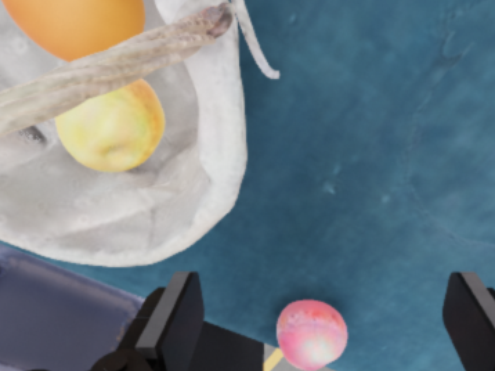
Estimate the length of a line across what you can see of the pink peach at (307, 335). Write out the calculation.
True size: about 7.3 cm
Opposite edges: (276, 335), (346, 335)
Size in pixels = 346 - 276 = 70 px
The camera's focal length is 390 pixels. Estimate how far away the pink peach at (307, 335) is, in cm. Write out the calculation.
Depth = focal length * true size / size in pixels = 390 * 7.3 / 70 = 40.7 cm
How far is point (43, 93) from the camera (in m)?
0.120
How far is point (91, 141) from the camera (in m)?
0.257
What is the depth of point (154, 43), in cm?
14.5
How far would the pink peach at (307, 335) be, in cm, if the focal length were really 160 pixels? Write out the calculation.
Depth = focal length * true size / size in pixels = 160 * 7.3 / 70 = 16.7 cm
